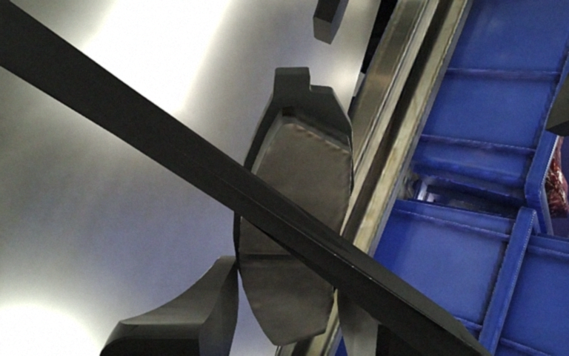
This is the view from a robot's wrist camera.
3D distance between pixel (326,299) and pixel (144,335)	0.077 m
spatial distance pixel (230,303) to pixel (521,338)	0.431 m
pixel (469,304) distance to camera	0.516 m
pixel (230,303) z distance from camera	0.159 m
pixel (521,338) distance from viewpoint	0.480 m
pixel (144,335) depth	0.107 m
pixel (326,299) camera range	0.167 m
